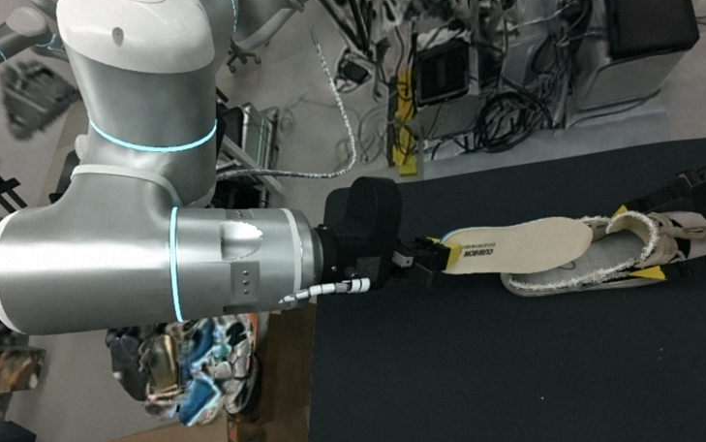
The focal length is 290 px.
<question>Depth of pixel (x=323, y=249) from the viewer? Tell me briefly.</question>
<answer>About 26.9 cm from the camera.</answer>
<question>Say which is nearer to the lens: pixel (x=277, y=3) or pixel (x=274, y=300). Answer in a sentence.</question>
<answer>Pretty sure it's pixel (x=274, y=300).</answer>
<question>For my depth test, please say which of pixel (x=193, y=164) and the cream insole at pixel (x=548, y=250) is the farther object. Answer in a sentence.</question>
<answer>The cream insole at pixel (x=548, y=250) is further away.</answer>
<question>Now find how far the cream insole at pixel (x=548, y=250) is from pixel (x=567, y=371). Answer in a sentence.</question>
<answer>That's roughly 21.9 cm.</answer>
